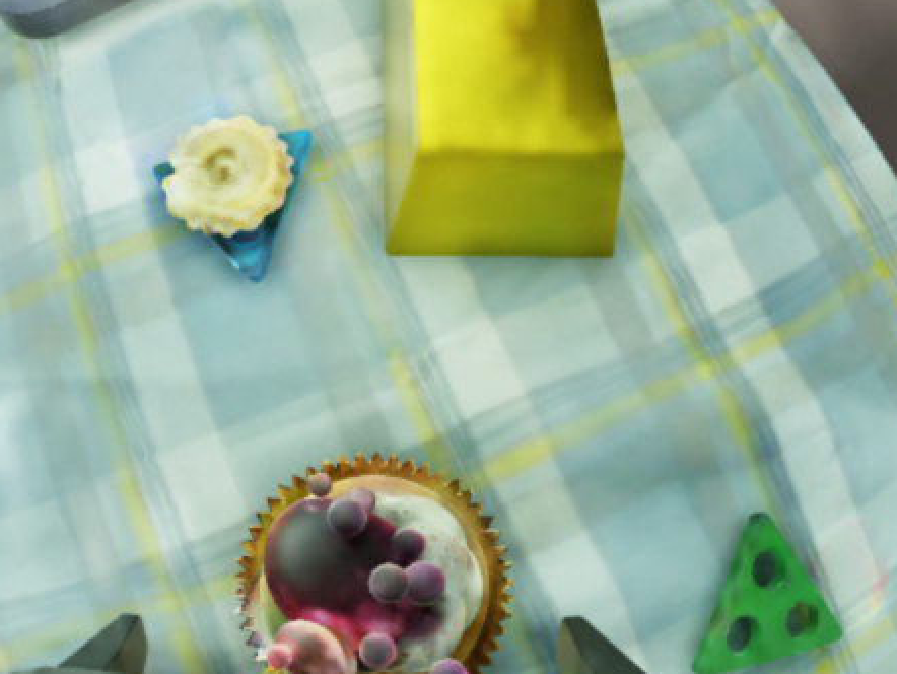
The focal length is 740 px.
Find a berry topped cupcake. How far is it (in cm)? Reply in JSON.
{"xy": [406, 605], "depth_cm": 14.5}
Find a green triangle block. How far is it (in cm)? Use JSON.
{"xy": [768, 610], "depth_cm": 18.9}
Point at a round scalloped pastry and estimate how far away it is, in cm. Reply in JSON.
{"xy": [218, 193], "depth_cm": 21.7}
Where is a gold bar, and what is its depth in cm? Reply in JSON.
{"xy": [518, 7], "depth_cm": 20.3}
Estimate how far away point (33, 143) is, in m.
0.243
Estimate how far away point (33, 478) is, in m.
0.209
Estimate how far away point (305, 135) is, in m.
0.234
